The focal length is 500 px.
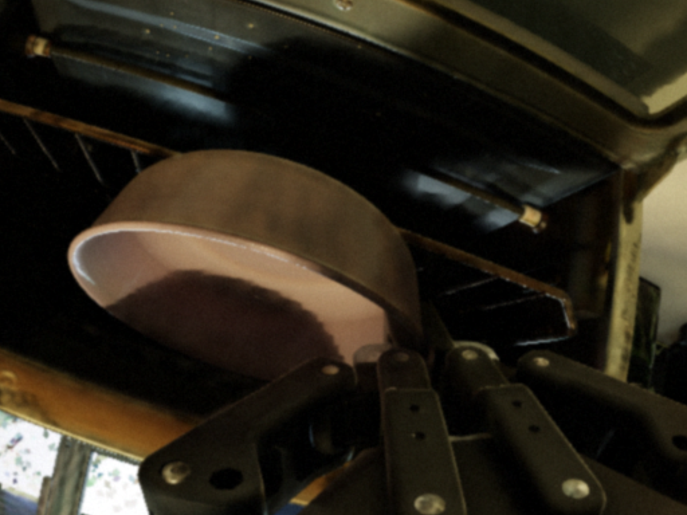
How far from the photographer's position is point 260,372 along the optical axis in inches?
8.05

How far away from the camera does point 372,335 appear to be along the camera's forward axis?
0.188m

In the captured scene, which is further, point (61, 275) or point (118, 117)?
point (61, 275)

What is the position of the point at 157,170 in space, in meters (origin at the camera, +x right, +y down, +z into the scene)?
(-0.049, -0.023, 0.127)

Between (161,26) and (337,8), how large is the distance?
9.6 cm

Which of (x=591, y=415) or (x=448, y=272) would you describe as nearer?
(x=591, y=415)

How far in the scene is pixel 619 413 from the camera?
0.101 meters

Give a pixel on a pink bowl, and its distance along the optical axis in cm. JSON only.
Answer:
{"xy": [224, 274], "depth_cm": 20.4}

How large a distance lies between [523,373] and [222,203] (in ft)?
0.278

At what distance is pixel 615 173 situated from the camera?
233 mm

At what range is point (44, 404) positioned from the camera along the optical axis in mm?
137

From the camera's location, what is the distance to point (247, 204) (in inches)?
4.42

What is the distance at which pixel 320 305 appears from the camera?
20.6 centimetres

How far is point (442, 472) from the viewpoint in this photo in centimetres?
7.6

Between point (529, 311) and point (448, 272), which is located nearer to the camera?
point (529, 311)

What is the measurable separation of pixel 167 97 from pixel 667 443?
1.022 feet

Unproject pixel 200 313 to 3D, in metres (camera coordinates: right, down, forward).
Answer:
(-0.059, 0.023, 0.202)

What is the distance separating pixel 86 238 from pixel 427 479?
100 mm
